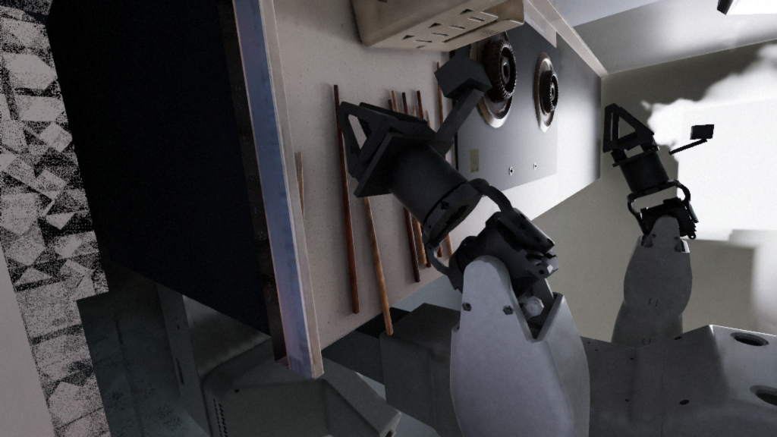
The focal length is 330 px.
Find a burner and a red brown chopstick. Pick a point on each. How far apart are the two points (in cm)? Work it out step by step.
Burner: at (507, 69), depth ≈ 67.2 cm
Red brown chopstick: at (350, 260), depth ≈ 38.3 cm
Gap across the image ≈ 45.8 cm
Depth gap = 67.2 - 38.3 = 28.9 cm
Distance = sqrt(gap across the image^2 + depth gap^2) = sqrt(45.8^2 + 28.9^2) = 54.2 cm
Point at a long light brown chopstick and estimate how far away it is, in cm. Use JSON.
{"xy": [388, 328], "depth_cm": 44.2}
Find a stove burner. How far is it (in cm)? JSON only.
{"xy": [543, 62], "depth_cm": 94.2}
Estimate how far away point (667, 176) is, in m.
0.557
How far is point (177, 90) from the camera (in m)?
0.377
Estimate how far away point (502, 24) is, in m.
0.438
